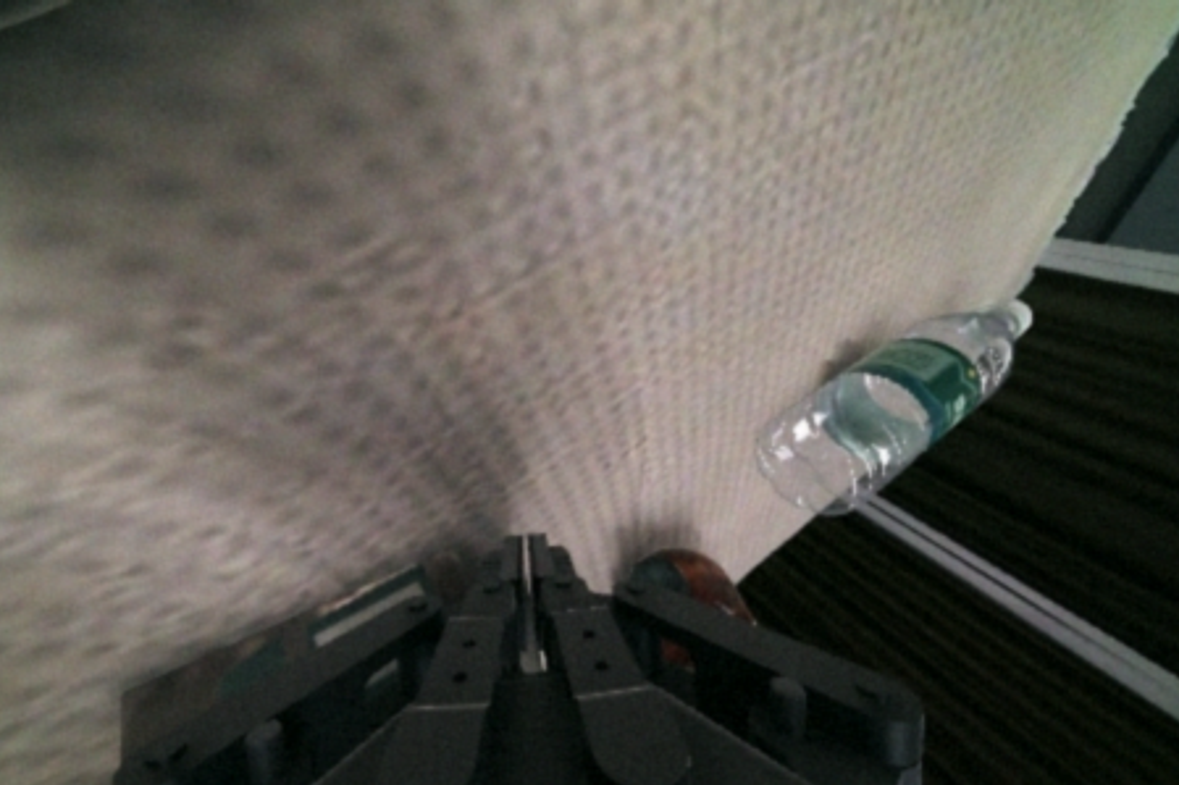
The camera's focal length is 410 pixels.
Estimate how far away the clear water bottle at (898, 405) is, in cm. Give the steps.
Physical span ≈ 6.2 cm
Edges: (864, 357), (929, 448)
Span in pixels = √((929 − 864)² + (448 − 357)²) = 112 px
Depth = focal length × physical span ÷ span in pixels = 410 × 6.2 ÷ 112 = 22.7 cm
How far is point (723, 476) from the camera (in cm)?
27.0
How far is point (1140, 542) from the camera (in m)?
0.469
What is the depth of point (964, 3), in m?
0.158
